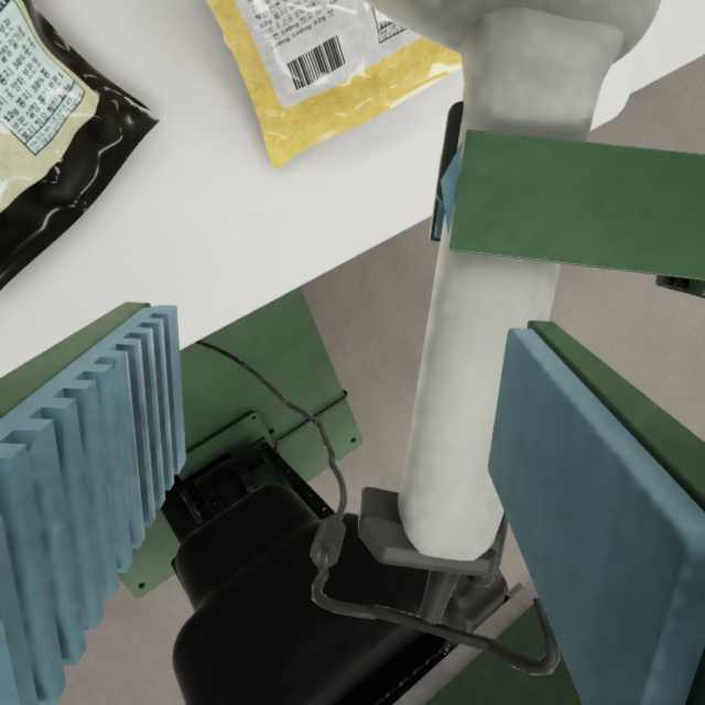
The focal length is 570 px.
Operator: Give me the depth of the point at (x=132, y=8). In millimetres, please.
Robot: About 341 millimetres from the camera.
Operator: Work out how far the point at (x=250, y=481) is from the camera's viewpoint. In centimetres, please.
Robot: Close to 93.1 centimetres.
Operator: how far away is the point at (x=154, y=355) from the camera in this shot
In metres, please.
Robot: Somewhere near 0.072 metres.
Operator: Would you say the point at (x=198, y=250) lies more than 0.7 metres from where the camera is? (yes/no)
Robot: No
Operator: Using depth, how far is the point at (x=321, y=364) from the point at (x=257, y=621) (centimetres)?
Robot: Approximately 57.6 centimetres.
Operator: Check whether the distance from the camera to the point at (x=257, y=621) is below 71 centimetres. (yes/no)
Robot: Yes
